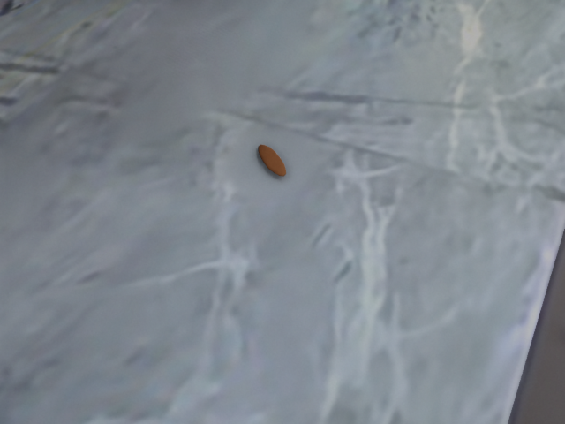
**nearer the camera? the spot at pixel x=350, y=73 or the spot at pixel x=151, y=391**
The spot at pixel x=151, y=391.

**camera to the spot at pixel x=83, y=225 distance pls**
116.1 cm.

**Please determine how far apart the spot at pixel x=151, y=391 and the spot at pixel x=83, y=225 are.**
19.9 cm.

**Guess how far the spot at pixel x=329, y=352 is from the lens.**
106.9 cm.

